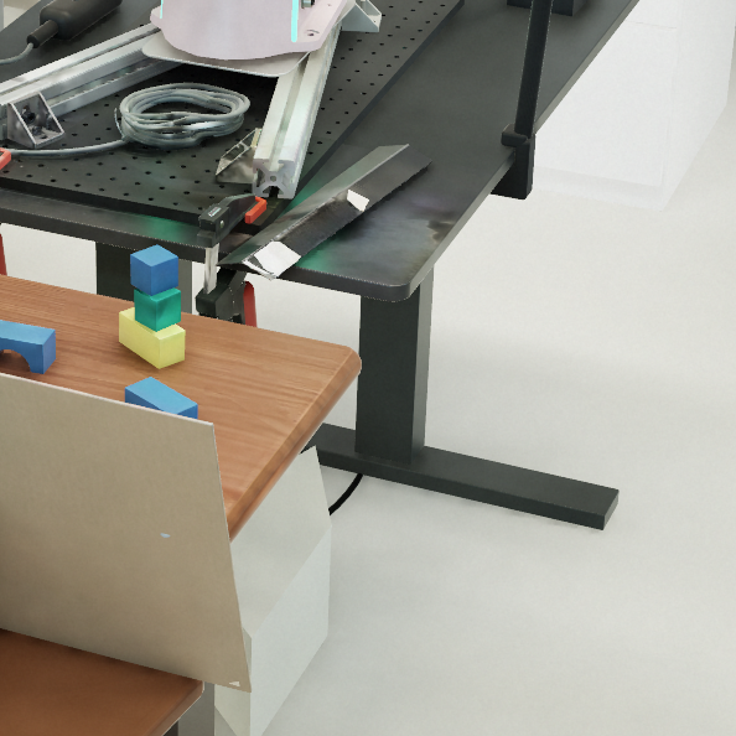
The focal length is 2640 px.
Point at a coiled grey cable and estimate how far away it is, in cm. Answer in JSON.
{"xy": [182, 135], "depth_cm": 255.3}
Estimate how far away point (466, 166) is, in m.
2.55
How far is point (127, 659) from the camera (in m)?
2.12
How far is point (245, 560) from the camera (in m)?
3.05
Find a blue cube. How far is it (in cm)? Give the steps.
Position in the image: (154, 267)
Endpoints: (130, 270), (178, 270)
Apparent span = 178 - 130 = 48 px
Actual span: about 4.1 cm
Distance from the camera = focal length * actual span / apparent span = 2640 * 4.1 / 48 = 225.5 cm
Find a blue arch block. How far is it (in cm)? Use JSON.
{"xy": [0, 332], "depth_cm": 224.9}
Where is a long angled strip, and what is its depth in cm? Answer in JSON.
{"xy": [343, 207], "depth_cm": 245.3}
